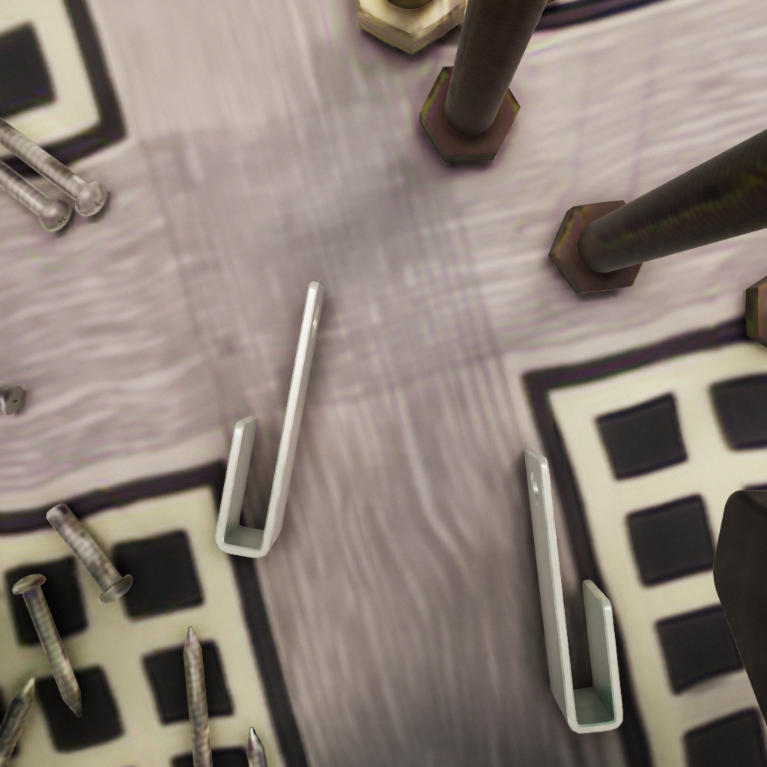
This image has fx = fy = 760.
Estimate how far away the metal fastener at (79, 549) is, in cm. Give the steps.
Real size ≈ 1.9 cm
Edge pixels: (46, 513), (122, 595)
Size in pixels = √((122 − 46)² + (595 − 513)²) = 112 px
Distance = focal length × real size / size in pixels = 760 × 1.9 / 112 = 12.9 cm
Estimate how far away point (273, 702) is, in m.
0.14
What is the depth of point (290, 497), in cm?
13.3
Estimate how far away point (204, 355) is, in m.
0.13
